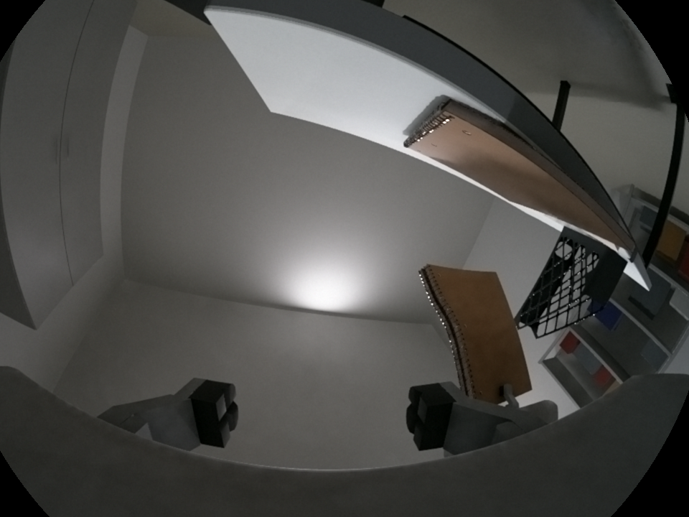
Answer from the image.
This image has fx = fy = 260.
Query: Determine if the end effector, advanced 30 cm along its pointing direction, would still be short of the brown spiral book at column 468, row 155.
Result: nope
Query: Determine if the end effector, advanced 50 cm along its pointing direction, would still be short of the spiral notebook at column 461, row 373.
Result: nope
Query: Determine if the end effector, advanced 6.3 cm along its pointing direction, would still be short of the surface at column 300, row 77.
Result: yep
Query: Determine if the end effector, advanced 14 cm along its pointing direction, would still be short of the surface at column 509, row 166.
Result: nope
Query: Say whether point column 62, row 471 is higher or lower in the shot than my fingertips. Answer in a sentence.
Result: Point column 62, row 471 is lower in the shot.
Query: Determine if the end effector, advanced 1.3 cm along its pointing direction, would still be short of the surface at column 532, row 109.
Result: yep
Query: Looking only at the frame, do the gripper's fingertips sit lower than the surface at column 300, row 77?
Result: Yep.
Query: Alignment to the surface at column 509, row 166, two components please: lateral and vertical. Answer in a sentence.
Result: Move 13.7 cm right and 11.9 cm up to align with the surface at column 509, row 166.
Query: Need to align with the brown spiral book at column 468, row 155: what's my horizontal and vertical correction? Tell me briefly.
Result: 12.8 cm right and 14.3 cm up, then it's aligned.
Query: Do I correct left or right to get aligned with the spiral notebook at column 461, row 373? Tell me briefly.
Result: From what I can see, right.
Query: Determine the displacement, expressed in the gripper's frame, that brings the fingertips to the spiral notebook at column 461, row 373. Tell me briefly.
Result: Move 19.7 cm right, 11.5 cm down and 24.4 cm forward.
